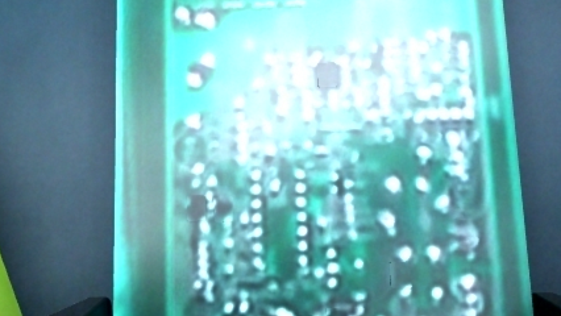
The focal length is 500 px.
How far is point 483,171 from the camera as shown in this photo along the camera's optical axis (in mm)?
105

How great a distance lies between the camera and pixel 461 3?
11.4cm

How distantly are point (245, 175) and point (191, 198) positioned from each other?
0.040ft

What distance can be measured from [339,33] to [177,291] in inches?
2.54

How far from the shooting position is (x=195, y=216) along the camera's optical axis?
0.102m

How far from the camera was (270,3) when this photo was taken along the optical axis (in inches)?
4.46

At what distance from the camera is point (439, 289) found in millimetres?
100

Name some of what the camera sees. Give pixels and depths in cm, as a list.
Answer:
- green circuit board [306,184]: 10.5 cm

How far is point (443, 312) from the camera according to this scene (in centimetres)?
9.9

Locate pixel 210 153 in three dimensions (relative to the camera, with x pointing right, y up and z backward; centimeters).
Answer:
(-1.5, 0.1, -10.6)

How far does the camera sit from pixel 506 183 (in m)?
0.105

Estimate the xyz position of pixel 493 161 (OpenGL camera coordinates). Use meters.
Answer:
(0.043, -0.001, -0.106)

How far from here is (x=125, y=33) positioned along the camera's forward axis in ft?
0.367

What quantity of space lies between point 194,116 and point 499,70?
0.065 m
